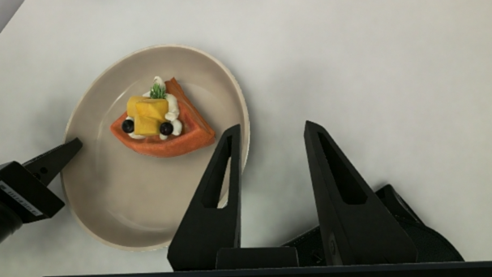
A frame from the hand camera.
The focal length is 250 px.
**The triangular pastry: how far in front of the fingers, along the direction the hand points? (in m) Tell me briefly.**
0.094 m more.

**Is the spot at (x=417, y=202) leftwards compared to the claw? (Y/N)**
N

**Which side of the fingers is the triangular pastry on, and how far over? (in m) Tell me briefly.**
0.094 m to the left, approximately.

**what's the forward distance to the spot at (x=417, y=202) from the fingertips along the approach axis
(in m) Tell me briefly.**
That'd be 0.029 m.

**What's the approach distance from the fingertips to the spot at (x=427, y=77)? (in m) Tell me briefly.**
The spot at (x=427, y=77) is 0.118 m ahead.

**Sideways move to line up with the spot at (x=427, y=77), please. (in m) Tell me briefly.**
0.150 m to the right or so.

